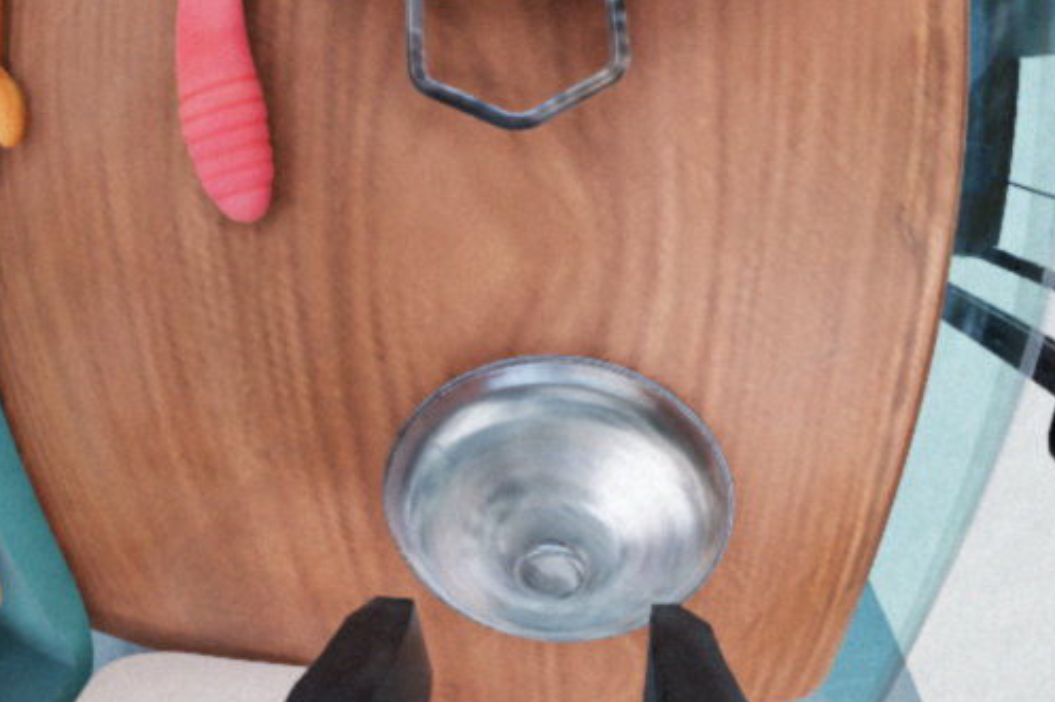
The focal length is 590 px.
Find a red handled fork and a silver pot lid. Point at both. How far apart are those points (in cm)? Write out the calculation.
Red handled fork: pixel (215, 1), depth: about 8.5 cm
Silver pot lid: pixel (608, 531), depth: about 13.8 cm
Offset across the image: about 14.2 cm
Depth offset = 13.8 - 8.5 = 5.3 cm
Straight-line distance = sqrt(offset across the image^2 + depth offset^2) = sqrt(14.2^2 + 5.3^2) = 15.2 cm
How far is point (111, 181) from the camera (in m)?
0.11
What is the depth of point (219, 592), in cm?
17.3
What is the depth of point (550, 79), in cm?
10.9
